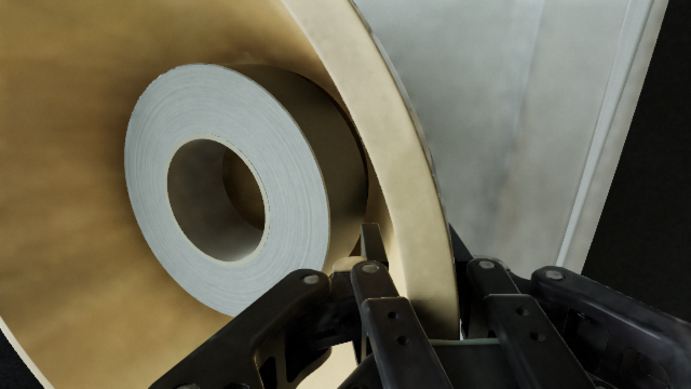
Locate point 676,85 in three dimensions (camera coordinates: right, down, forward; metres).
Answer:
(0.275, -0.090, 0.325)

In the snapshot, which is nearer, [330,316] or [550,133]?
[330,316]

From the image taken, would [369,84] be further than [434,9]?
No

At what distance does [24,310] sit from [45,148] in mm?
107

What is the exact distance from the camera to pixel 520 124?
233mm

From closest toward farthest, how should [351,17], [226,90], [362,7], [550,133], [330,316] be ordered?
1. [351,17]
2. [330,316]
3. [226,90]
4. [550,133]
5. [362,7]

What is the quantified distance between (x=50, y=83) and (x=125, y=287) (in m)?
0.146

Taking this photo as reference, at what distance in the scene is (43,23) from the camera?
0.685ft

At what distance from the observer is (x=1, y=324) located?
0.823 feet

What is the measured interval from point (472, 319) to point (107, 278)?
27.1 cm

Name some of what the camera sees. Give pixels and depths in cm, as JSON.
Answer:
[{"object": "plastic storage box", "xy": [625, 44], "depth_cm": 20.5}]

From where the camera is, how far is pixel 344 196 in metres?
0.211

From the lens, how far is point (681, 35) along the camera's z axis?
314mm

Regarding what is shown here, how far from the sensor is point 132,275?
29.2 centimetres

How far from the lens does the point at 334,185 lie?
20.1cm

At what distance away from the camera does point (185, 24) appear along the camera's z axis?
9.00 inches

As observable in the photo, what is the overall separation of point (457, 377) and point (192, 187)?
8.88 inches

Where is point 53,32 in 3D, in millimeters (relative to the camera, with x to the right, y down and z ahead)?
(-161, -89, 215)
